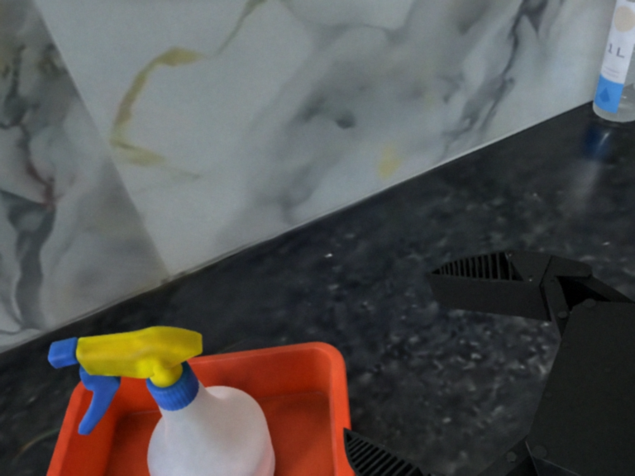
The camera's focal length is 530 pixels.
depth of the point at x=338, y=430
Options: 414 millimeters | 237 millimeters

414 millimeters

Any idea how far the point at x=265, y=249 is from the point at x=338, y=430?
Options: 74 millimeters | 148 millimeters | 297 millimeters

297 millimeters

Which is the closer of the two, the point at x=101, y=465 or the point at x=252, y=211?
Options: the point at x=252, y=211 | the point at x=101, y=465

the point at x=101, y=465

